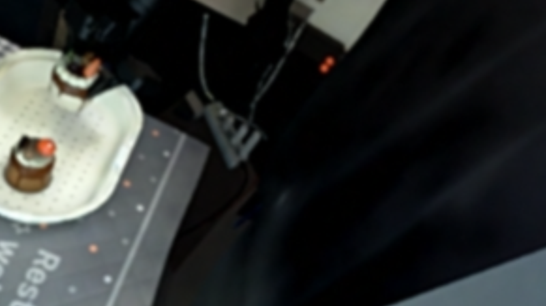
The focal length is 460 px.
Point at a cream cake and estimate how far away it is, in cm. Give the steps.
Pixel: (75, 83)
Endpoints: (67, 110), (78, 56)
Span in the image = √((78 - 67)² + (110 - 56)²) = 55 px
Real span ≈ 7.6 cm
Distance = focal length · real span / span in the image = 460 · 7.6 / 55 = 63.6 cm
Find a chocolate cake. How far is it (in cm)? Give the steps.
Pixel: (40, 158)
Endpoints: (25, 193), (34, 137)
Span in the image = √((34 - 25)² + (193 - 137)²) = 57 px
Real span ≈ 7.5 cm
Distance = focal length · real span / span in the image = 460 · 7.5 / 57 = 60.5 cm
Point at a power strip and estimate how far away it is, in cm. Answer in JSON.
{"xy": [239, 153], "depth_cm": 128.8}
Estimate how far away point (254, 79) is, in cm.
100.3
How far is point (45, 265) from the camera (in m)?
0.558
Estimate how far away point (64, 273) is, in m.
0.563
